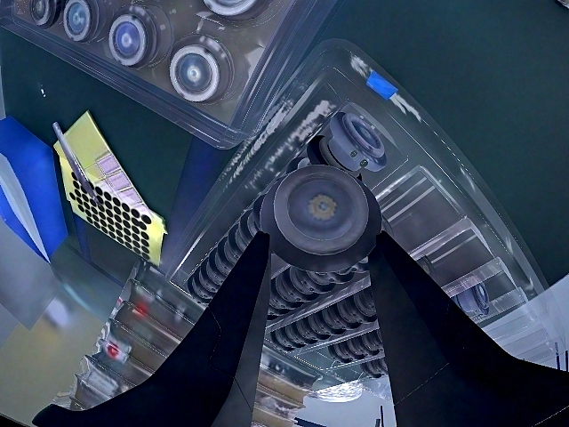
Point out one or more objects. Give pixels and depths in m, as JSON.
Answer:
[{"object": "black dot sticker sheet", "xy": [131, 222], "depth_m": 0.299}, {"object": "round flanged component", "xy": [331, 229], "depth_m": 0.088}]

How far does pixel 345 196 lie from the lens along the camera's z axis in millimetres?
92

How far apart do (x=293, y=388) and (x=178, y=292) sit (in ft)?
0.768

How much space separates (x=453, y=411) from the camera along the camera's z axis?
0.141 feet

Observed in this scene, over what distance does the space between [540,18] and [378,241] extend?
0.528 ft

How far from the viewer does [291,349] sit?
30.9cm

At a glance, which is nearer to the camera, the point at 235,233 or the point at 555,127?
the point at 555,127

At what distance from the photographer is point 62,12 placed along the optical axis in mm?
133

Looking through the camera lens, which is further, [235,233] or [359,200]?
[235,233]

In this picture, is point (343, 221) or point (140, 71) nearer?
point (343, 221)

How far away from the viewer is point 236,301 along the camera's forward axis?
0.064 metres

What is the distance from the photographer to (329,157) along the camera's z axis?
0.151 metres

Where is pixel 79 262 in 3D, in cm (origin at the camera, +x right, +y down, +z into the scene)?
(-38.6, 9.3, 45.0)

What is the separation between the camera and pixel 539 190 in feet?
0.493

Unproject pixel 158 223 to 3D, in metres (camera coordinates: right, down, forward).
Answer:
(-0.131, 0.011, 0.283)

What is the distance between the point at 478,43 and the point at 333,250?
0.462ft

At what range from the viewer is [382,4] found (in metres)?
0.120

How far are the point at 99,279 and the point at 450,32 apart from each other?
60.0 cm
